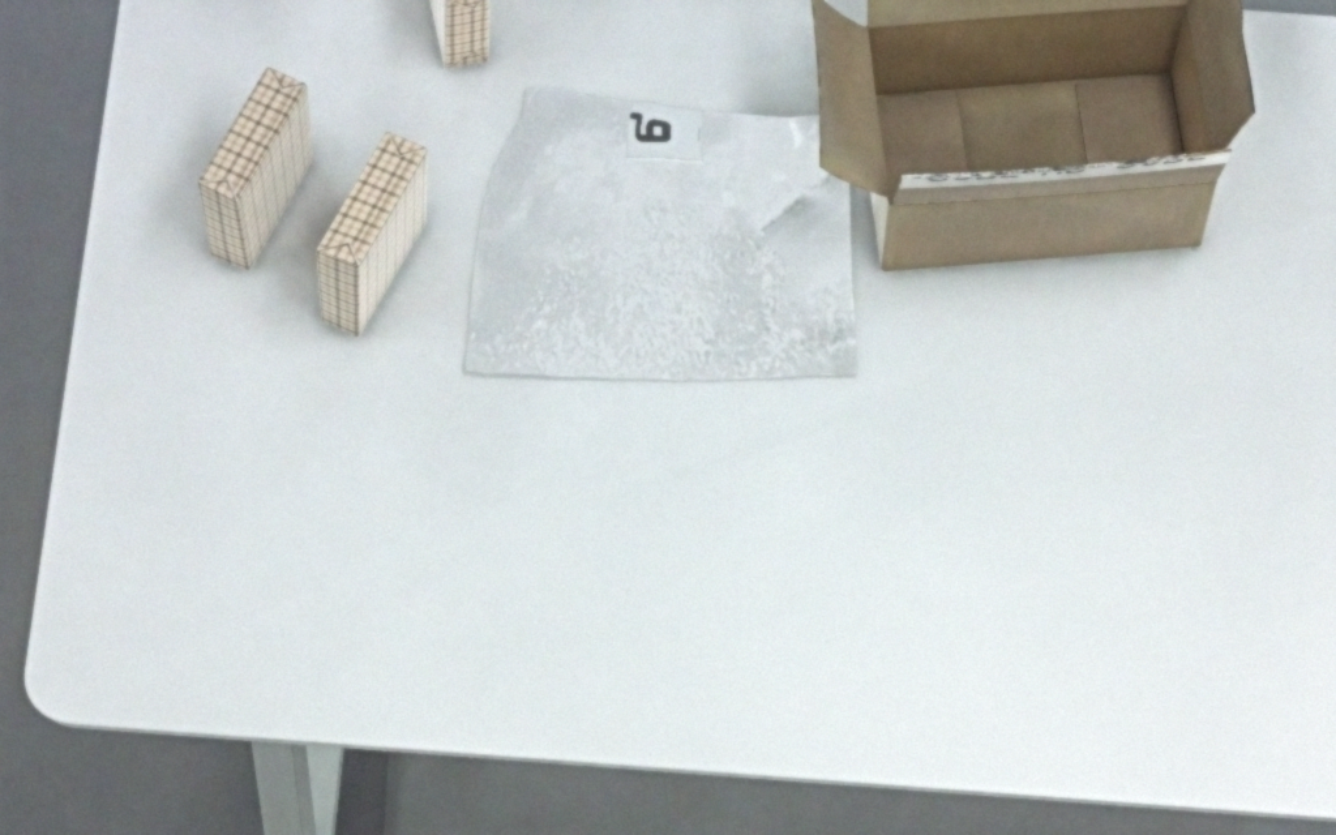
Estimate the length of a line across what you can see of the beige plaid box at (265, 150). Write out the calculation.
Real span: about 13.5 cm
Edge pixels: (210, 250), (304, 83)
Apparent span = sqrt((304 - 210)^2 + (250 - 83)^2) = 192 px
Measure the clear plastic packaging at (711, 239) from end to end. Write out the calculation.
Real span: about 25.4 cm
Edge pixels: (479, 229), (850, 245)
Apparent span = sqrt((850 - 479)^2 + (245 - 229)^2) = 371 px
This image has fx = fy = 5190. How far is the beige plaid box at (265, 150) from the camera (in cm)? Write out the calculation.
Depth = focal length * real span / apparent span = 5190 * 13.5 / 192 = 364.9 cm
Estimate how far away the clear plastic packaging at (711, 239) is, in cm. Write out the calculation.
Depth = focal length * real span / apparent span = 5190 * 25.4 / 371 = 355.3 cm
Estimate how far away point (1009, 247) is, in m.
3.522
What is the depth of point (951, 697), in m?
3.403
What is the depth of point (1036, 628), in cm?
342.6
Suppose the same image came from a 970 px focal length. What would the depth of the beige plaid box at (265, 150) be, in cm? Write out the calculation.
Depth = focal length * real span / apparent span = 970 * 13.5 / 192 = 68.2 cm
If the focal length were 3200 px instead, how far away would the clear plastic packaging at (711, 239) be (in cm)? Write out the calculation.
Depth = focal length * real span / apparent span = 3200 * 25.4 / 371 = 219.1 cm
